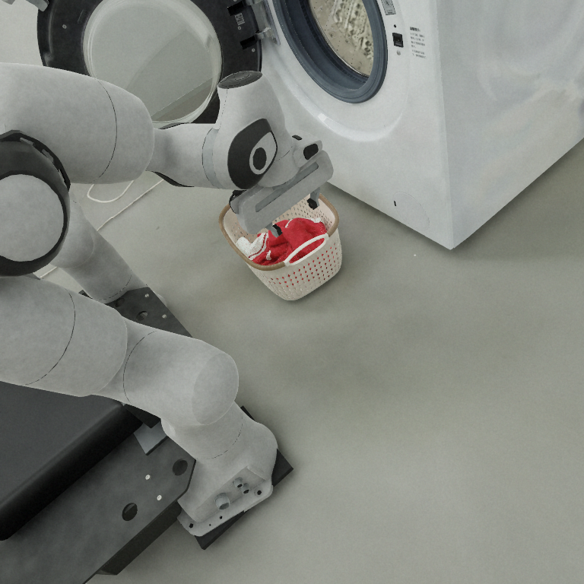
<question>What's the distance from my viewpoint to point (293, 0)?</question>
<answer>About 105.5 centimetres.</answer>
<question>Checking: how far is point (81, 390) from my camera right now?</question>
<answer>About 53.5 centimetres.</answer>
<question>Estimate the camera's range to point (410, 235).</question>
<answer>About 118.3 centimetres.</answer>
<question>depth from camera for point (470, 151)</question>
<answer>About 92.7 centimetres.</answer>
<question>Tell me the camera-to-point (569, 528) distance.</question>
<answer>About 72.2 centimetres.</answer>
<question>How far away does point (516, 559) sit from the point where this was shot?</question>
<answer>About 71.9 centimetres.</answer>
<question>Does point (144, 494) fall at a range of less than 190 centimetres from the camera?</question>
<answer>Yes.</answer>
